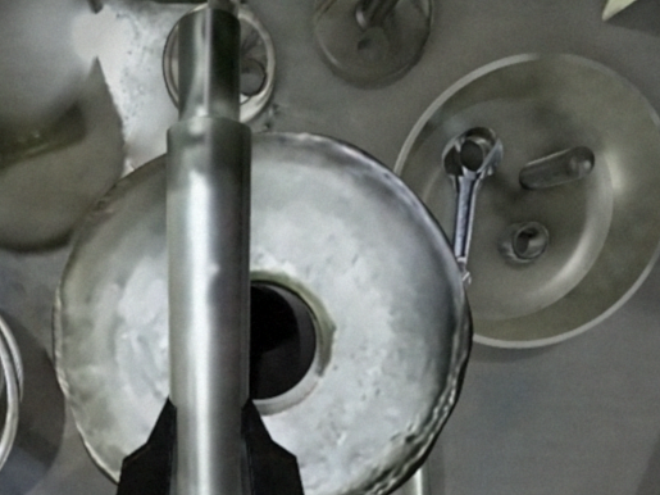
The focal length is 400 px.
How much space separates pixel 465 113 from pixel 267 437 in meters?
0.378

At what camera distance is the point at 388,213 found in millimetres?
177

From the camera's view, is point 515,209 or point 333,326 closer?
point 333,326

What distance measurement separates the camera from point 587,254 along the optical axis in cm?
45.1

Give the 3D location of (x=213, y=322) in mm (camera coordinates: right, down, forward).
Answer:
(-31, 20, 100)

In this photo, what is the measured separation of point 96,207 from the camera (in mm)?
144

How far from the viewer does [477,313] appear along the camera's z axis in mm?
417

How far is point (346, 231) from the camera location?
0.171 metres

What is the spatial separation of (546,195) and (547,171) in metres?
0.044

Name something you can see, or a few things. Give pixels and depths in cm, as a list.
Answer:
- long steel rod (213, 272): 10.1 cm

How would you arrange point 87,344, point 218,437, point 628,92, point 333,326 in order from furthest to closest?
point 628,92 > point 333,326 > point 87,344 > point 218,437

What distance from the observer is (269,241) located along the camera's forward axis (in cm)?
16.2

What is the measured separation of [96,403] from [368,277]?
12.1cm

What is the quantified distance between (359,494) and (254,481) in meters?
0.104

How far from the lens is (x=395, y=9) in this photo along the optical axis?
40.3 centimetres

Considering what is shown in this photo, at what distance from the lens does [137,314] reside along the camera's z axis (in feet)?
0.469

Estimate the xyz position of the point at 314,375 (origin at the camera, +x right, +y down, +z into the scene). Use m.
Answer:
(-0.008, 0.054, 0.165)

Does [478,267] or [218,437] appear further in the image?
[478,267]
